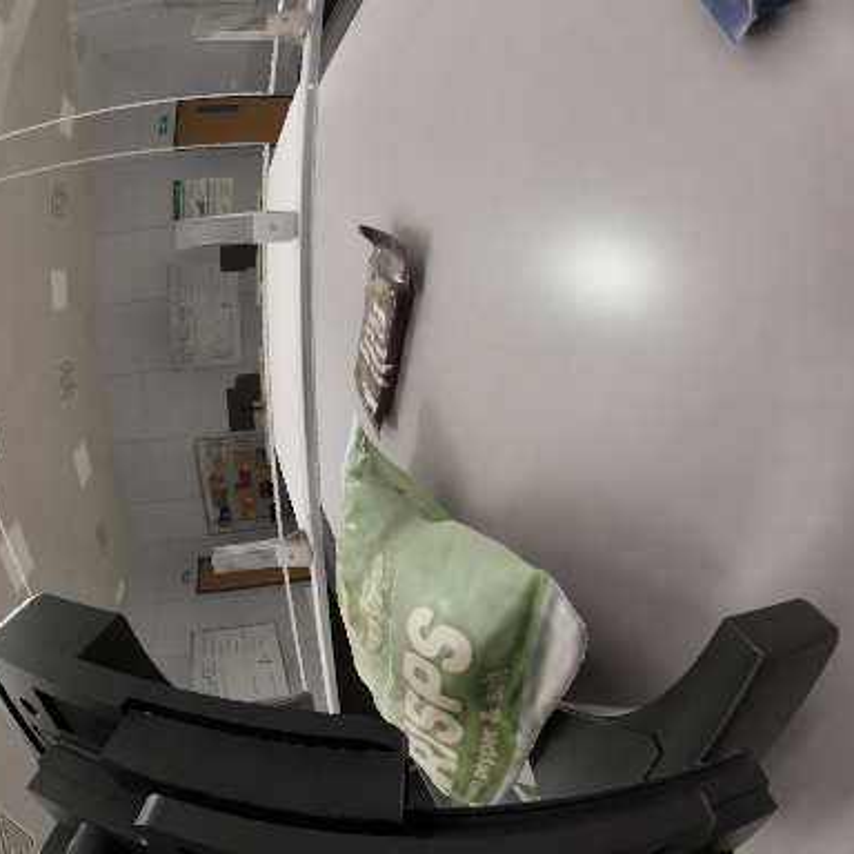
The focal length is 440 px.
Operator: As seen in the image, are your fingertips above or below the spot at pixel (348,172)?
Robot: Below.
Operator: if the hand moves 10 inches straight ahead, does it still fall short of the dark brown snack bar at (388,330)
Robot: No.
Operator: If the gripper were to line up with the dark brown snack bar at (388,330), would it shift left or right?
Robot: Left.
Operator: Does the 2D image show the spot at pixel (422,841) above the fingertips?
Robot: No.
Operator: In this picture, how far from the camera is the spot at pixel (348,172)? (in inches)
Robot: 13.9 inches.
